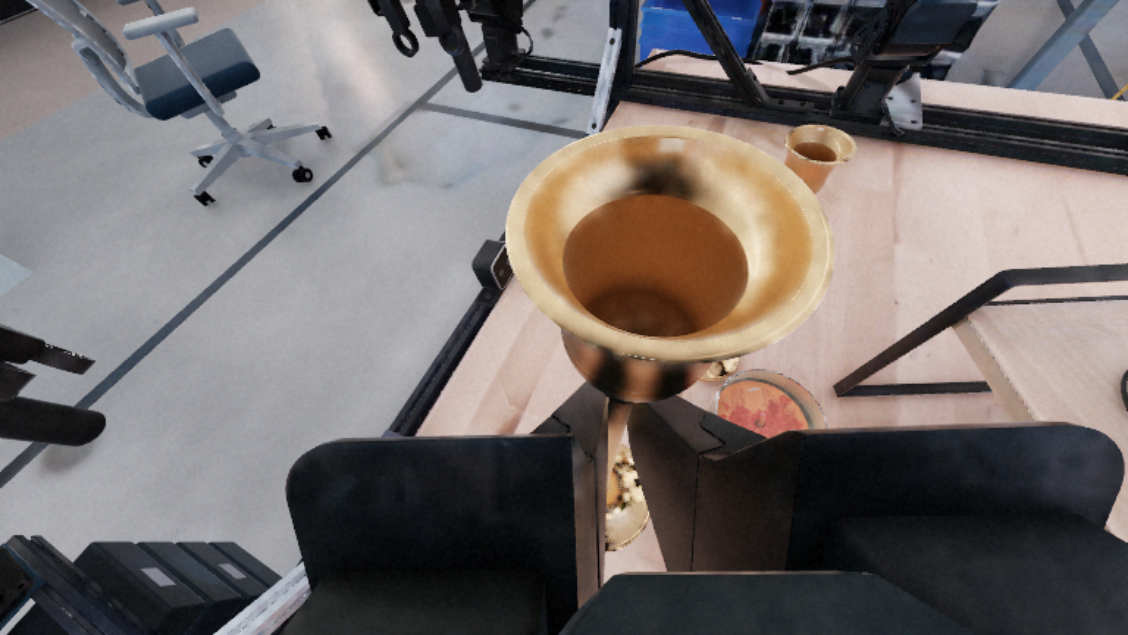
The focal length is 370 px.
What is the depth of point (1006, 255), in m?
0.424
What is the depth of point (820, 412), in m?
0.267
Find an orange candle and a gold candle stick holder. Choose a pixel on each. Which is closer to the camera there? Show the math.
Orange candle: pixel (786, 382), depth ≈ 28.5 cm
Gold candle stick holder: pixel (620, 263), depth ≈ 6.0 cm
Comparison: 6.0 < 28.5
Closer: gold candle stick holder
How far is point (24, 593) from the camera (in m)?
0.300
